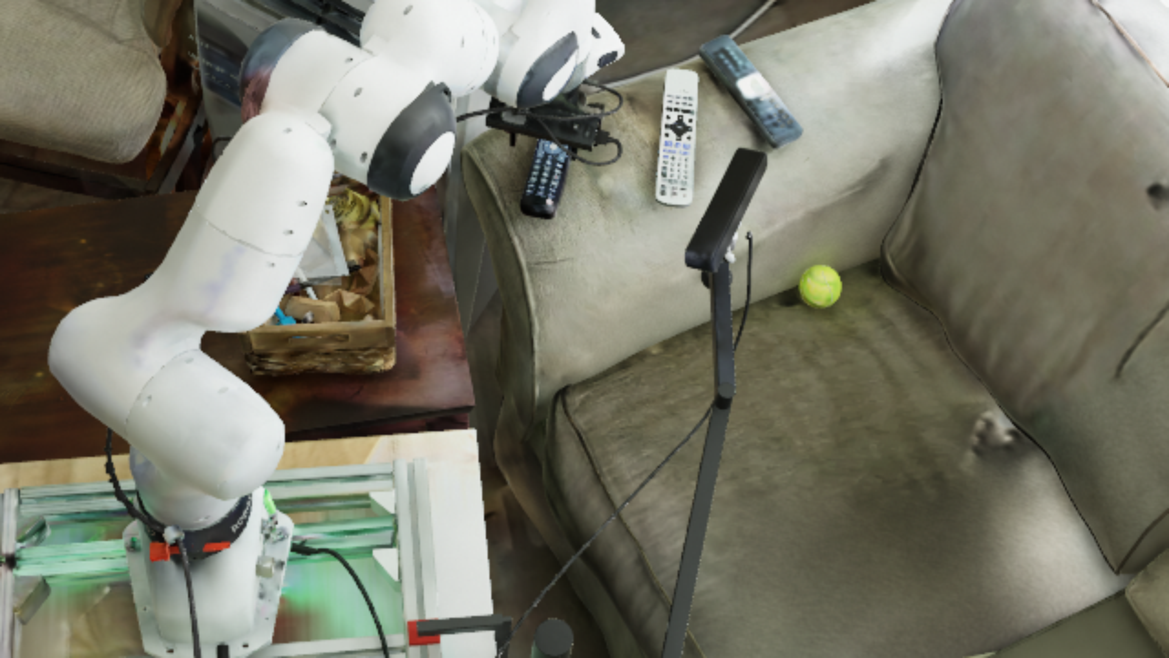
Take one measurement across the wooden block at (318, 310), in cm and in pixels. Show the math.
Actual size ≈ 7.0 cm
Endpoints: (286, 306), (339, 314)
Size in the image = √((339 − 286)² + (314 − 306)²) = 54 px
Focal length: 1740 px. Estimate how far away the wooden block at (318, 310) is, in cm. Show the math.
Distance from the camera = focal length × actual size ÷ size in the image = 1740 × 7.0 ÷ 54 = 225.6 cm
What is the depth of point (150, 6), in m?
2.635
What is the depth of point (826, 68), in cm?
243.1
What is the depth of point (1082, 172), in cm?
228.7
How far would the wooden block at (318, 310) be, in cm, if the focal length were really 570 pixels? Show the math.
Distance from the camera = focal length × actual size ÷ size in the image = 570 × 7.0 ÷ 54 = 73.9 cm
